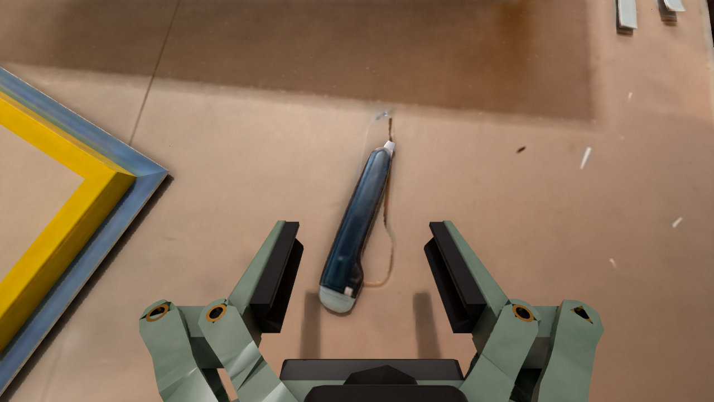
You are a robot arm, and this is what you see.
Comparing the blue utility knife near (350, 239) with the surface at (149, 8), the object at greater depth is the surface at (149, 8).
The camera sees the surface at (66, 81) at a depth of 22 cm.
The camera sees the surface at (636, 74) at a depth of 22 cm.
